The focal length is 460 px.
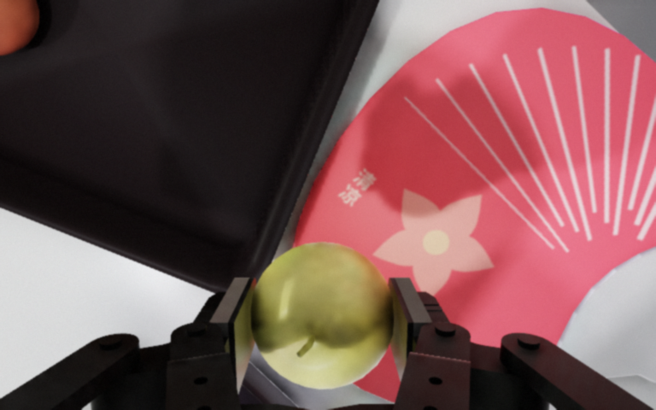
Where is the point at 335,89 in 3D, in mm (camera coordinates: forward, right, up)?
(209, 3, 53)

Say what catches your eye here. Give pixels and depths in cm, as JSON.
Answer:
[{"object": "yellow-green fruit", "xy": [326, 342], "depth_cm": 13.7}]

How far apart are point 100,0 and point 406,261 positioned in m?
0.211

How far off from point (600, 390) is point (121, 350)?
0.101m

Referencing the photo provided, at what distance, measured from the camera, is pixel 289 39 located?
23.5 cm

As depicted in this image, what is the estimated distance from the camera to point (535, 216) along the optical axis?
9.80 inches

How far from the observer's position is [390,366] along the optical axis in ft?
0.883

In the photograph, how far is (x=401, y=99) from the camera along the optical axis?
0.786ft

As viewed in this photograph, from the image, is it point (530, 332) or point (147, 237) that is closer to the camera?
point (147, 237)

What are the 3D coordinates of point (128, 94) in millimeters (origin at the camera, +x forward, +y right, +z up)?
(243, -105, 58)

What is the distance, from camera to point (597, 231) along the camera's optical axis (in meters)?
0.249

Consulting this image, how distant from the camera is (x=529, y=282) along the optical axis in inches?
10.09

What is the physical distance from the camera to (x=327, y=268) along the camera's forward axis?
5.37 inches

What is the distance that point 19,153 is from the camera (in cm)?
25.1

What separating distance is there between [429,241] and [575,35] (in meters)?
0.128

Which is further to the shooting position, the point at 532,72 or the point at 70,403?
the point at 532,72

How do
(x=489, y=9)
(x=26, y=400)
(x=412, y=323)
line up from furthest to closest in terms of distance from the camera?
(x=489, y=9)
(x=412, y=323)
(x=26, y=400)

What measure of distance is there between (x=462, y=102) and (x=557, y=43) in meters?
0.054
